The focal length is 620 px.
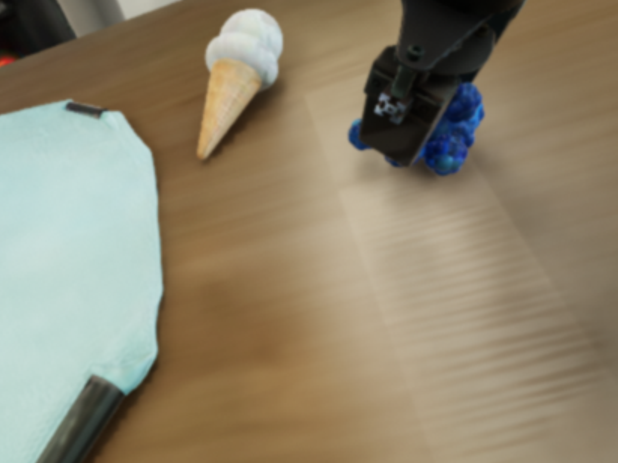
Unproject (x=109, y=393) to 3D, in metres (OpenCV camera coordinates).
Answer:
(-0.076, 0.062, 0.228)

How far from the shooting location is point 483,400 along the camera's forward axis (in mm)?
214

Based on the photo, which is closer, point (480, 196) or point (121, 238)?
point (480, 196)

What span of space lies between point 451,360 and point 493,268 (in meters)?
0.04

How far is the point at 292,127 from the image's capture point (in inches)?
13.35

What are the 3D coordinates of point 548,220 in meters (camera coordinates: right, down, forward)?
(0.091, -0.005, 0.261)

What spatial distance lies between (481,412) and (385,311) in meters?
0.05

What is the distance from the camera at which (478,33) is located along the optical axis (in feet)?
0.72

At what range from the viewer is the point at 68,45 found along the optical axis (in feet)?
1.59

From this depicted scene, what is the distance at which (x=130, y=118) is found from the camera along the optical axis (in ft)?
1.26

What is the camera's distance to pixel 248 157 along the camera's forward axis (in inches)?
12.96

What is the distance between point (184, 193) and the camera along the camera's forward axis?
32.0 centimetres

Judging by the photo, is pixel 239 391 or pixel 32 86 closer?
pixel 239 391

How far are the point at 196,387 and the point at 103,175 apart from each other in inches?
6.27

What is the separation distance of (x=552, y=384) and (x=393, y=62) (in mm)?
117

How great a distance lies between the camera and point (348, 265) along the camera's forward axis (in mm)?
264

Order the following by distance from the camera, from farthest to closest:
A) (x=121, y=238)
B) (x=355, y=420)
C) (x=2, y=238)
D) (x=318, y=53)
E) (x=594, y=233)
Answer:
(x=318, y=53) → (x=2, y=238) → (x=121, y=238) → (x=594, y=233) → (x=355, y=420)

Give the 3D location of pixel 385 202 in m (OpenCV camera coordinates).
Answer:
(0.033, -0.013, 0.285)

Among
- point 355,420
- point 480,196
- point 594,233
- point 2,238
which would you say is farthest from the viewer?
point 2,238

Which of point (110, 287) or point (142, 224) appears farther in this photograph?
point (142, 224)

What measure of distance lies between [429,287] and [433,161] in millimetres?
57

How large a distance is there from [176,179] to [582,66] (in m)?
0.21

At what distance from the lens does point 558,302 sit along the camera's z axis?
234mm
